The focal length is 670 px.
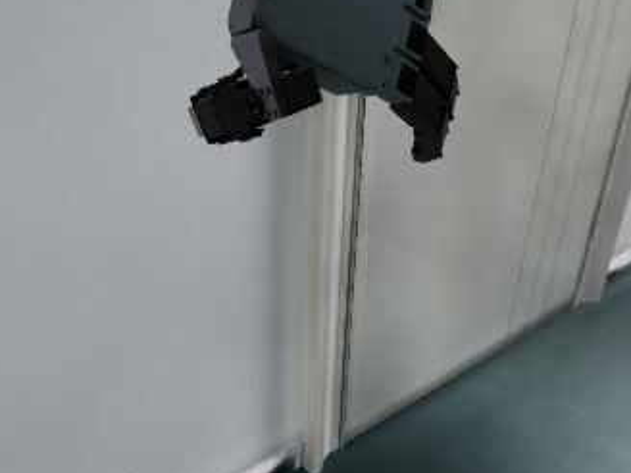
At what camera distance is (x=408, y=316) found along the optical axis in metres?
1.370

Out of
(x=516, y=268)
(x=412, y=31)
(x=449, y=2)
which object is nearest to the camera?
(x=412, y=31)

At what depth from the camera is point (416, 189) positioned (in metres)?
1.232

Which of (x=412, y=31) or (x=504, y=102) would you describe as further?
(x=504, y=102)

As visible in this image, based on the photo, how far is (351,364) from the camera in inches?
51.05

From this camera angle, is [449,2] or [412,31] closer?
[412,31]

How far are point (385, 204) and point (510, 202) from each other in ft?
1.357

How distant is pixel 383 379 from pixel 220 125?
1085 mm

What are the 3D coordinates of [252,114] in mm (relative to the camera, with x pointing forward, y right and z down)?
(345, -32, -62)

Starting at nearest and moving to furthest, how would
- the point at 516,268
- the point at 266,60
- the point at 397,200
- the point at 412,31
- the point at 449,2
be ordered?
the point at 266,60 → the point at 412,31 → the point at 449,2 → the point at 397,200 → the point at 516,268

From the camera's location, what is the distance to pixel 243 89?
0.355 m

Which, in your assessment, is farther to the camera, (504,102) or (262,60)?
(504,102)

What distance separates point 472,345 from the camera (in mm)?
1599

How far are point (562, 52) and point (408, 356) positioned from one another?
0.699m

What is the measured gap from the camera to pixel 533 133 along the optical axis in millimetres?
1428

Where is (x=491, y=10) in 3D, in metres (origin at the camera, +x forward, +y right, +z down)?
(1.188, 0.304, -0.389)

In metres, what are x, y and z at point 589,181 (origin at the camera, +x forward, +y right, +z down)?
(1.686, 0.684, -0.134)

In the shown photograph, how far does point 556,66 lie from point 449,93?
1.065m

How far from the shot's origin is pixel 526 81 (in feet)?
4.391

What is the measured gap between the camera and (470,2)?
1144mm

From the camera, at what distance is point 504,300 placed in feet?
5.333

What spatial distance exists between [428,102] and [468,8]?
810 mm

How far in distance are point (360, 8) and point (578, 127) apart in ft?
4.326
